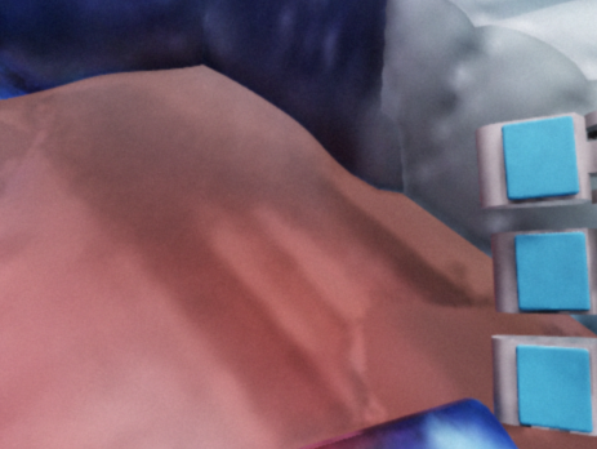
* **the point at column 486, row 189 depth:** 5.8 inches.
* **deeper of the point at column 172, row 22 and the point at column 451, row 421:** The point at column 172, row 22.
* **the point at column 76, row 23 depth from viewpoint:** 10.5 inches.
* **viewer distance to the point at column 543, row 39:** 6.2 inches.
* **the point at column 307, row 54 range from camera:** 10.7 inches.
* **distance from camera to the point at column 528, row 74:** 6.6 inches.
